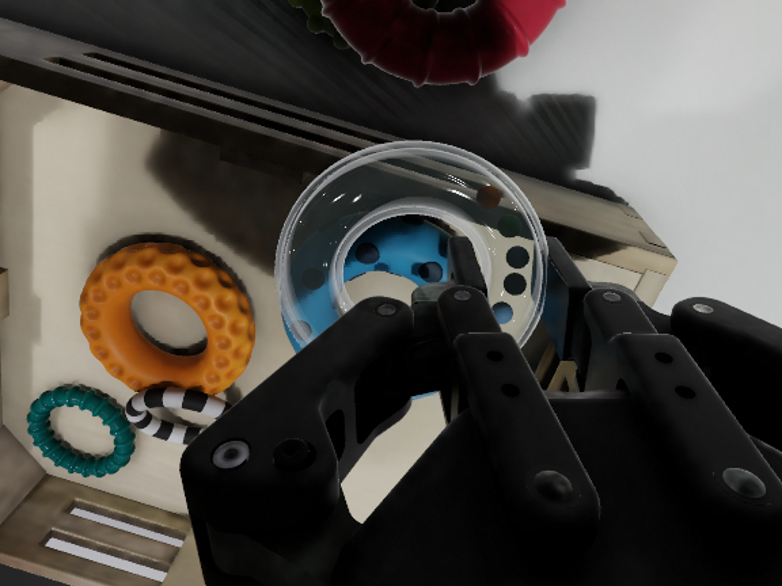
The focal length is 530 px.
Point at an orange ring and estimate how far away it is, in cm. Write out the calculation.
Pixel: (231, 333)
Opposite edges: (81, 313), (254, 322)
Apparent size = √((254 - 81)² + (322 - 313)²) = 173 px
Physical size ≈ 8.4 cm
Distance from the camera = focal length × physical size / apparent size = 530 × 8.4 / 173 = 25.7 cm
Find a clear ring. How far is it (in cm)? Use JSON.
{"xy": [478, 190], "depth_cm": 14.2}
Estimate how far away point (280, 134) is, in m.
0.186
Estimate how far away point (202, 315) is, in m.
0.247
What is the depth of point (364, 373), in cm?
12.2
